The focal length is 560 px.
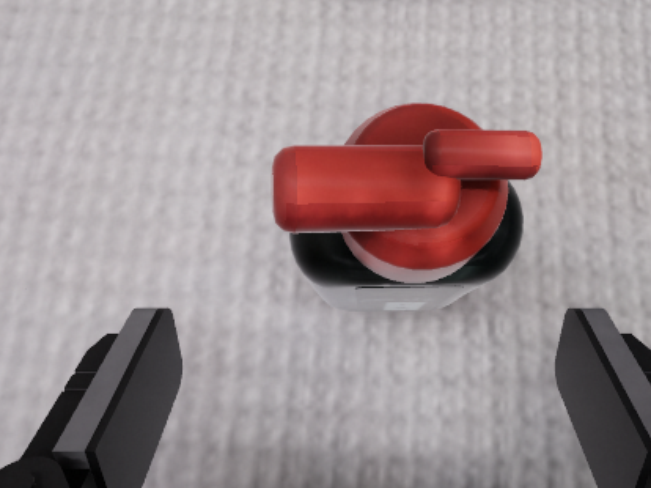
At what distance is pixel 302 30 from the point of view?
0.677 feet

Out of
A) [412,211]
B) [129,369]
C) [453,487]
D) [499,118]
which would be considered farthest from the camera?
[499,118]

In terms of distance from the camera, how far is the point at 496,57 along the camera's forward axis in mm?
199

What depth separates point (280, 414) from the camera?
0.181m

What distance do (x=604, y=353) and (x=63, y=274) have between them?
16.7 cm

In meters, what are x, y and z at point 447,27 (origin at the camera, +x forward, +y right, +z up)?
(0.203, 0.047, 0.083)

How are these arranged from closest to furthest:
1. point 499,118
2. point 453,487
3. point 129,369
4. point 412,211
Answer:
point 412,211 < point 129,369 < point 453,487 < point 499,118

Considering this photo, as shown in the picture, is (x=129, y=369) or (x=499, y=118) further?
(x=499, y=118)

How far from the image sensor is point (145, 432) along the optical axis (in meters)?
0.112

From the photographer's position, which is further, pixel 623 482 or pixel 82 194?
pixel 82 194

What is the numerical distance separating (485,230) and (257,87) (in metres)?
0.141

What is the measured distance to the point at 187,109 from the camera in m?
0.203

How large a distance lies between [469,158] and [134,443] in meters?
0.079

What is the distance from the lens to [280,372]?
0.183 meters

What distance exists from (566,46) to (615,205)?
0.063m

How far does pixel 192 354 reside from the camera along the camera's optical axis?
18.6 centimetres

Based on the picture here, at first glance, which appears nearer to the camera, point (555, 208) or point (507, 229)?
point (507, 229)

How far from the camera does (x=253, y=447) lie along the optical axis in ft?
0.589

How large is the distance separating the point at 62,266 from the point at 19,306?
0.018m

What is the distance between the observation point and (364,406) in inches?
7.06

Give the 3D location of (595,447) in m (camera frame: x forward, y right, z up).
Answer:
(0.106, 0.051, -0.038)

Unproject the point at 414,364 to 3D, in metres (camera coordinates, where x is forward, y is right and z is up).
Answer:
(0.181, 0.029, -0.038)
